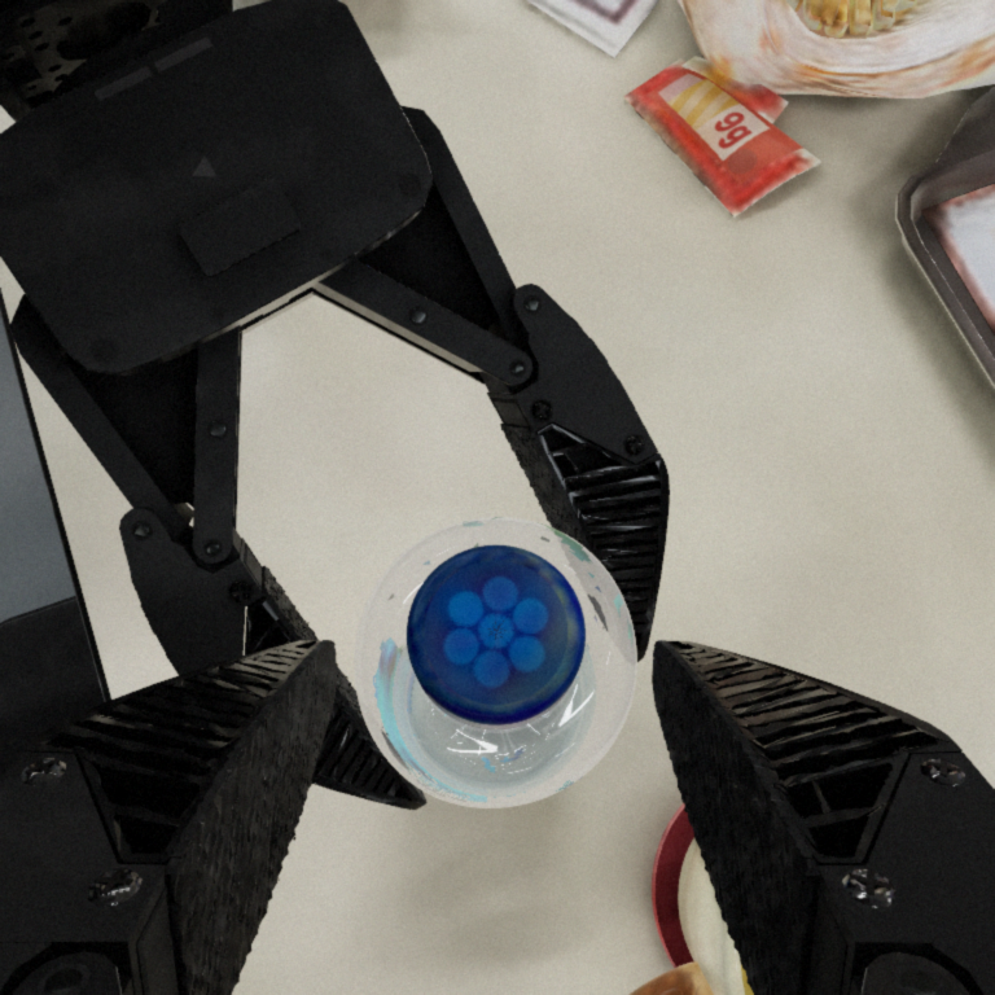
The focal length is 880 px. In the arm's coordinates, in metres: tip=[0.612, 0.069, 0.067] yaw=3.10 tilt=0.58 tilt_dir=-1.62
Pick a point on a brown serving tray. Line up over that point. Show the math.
Brown serving tray: pixel (976, 158)
Where the gripper would land: (494, 699)
Gap right in the image ≈ 0.222 m
Gap up in the image ≈ 0.245 m
Image right, in the arm's axes = (cos(yaw), sin(yaw)) = (cos(3.10), sin(3.10)) = (-0.999, 0.042)
Image up, in the arm's axes = (-sin(yaw), cos(yaw)) = (-0.042, -0.999)
Move = gap right × image right + gap up × image up = 0.222 × (-0.999, 0.042) + 0.245 × (-0.042, -0.999) = (-0.232, -0.235) m
Goal = tip + move = (0.612, 0.069) + (-0.232, -0.235) = (0.380, -0.166) m
Distance to move = √((-0.232)² + (-0.235)²) = 0.330 m
Already lined up (within 0.02 m)? 0.330 ≥ 0.02, so no
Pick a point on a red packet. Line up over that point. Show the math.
Red packet: pixel (724, 118)
Where the gripper would land: (494, 699)
Gap right in the image ≈ 0.111 m
Gap up in the image ≈ 0.276 m
Image right, in the arm's axes = (cos(yaw), sin(yaw)) = (cos(3.10), sin(3.10)) = (-0.999, 0.042)
Image up, in the arm's axes = (-sin(yaw), cos(yaw)) = (-0.042, -0.999)
Move = gap right × image right + gap up × image up = 0.111 × (-0.999, 0.042) + 0.276 × (-0.042, -0.999) = (-0.122, -0.271) m
Goal = tip + move = (0.612, 0.069) + (-0.122, -0.271) = (0.490, -0.202) m
Distance to move = √((-0.122)² + (-0.271)²) = 0.297 m
Already lined up (within 0.02 m)? 0.297 ≥ 0.02, so no
